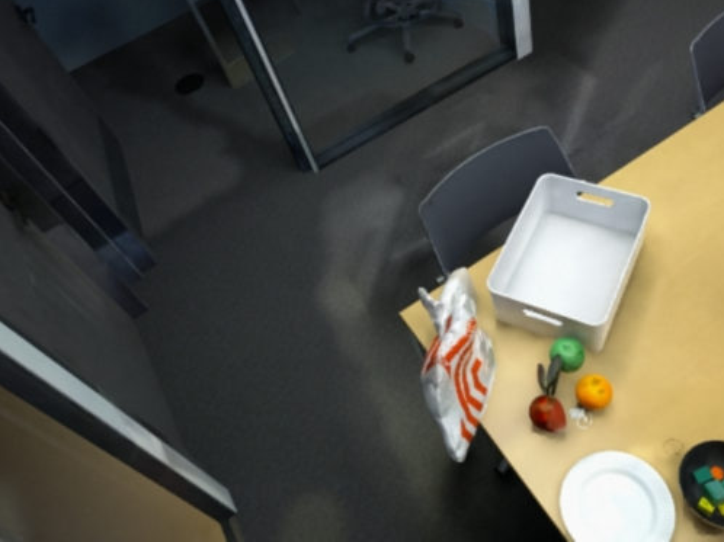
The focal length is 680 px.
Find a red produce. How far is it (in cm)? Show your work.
Location: (541, 407)
Endpoints: (543, 366), (549, 431)
Size in pixels = sqrt((549 - 543)**2 + (431 - 366)**2) = 65 px
Physical size ~ 14.6 cm
Distance = focal length * physical size / size in pixels = 680 * 14.6 / 65 = 152.7 cm
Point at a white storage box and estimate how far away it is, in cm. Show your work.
Location: (567, 233)
Endpoints: (537, 334), (594, 184)
Size in pixels = sqrt((594 - 537)**2 + (334 - 184)**2) = 160 px
Physical size ~ 41.2 cm
Distance = focal length * physical size / size in pixels = 680 * 41.2 / 160 = 175.1 cm
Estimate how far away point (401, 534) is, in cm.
242.8
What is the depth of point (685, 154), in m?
1.944
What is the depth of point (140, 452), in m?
2.032
